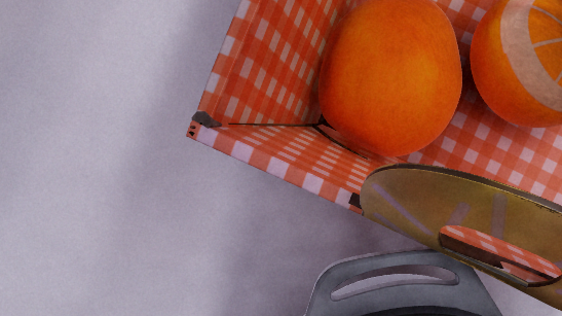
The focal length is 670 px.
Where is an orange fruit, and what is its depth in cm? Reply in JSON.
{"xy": [408, 56], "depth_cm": 22.0}
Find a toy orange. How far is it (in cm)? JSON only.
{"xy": [526, 70], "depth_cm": 22.0}
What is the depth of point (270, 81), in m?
0.205
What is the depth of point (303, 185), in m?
0.183
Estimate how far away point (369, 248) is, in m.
0.282
